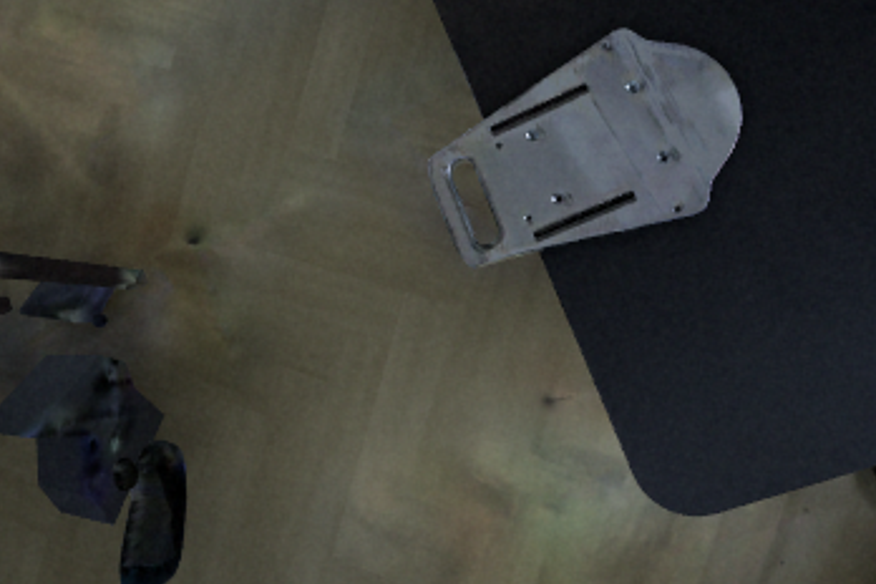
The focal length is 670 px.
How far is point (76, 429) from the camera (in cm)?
125.2
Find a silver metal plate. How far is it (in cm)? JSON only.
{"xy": [607, 139], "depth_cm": 62.0}
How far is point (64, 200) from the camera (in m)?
1.699
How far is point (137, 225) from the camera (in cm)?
163.9
